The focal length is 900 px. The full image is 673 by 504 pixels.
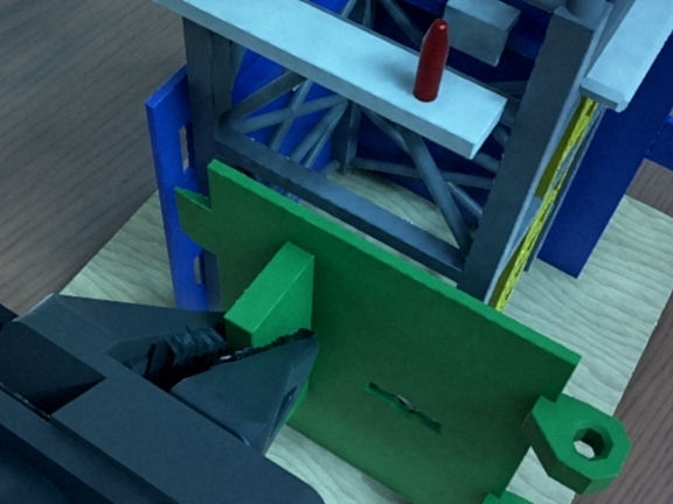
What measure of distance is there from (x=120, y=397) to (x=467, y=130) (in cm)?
8.0

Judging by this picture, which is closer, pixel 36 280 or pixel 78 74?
pixel 36 280

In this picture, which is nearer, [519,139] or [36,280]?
[519,139]

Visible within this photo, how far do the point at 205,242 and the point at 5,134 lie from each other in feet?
0.615

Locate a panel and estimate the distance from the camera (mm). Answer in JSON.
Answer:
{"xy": [416, 322], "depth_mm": 210}

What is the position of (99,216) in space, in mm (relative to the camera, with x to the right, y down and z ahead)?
(-97, -15, 367)

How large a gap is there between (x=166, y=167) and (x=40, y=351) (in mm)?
87

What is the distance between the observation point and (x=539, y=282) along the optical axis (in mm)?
345

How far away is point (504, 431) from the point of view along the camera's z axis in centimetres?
22.3

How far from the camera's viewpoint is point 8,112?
39.4 centimetres

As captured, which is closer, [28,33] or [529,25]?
[529,25]

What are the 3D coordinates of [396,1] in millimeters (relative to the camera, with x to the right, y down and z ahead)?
(20, -82, 296)

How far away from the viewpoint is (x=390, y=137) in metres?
0.337

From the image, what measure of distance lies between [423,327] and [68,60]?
27.1 centimetres

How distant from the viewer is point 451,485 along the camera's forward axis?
0.867ft

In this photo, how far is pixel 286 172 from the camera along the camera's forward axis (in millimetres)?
236

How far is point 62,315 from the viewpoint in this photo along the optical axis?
0.172m

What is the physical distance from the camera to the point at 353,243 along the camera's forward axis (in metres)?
0.202
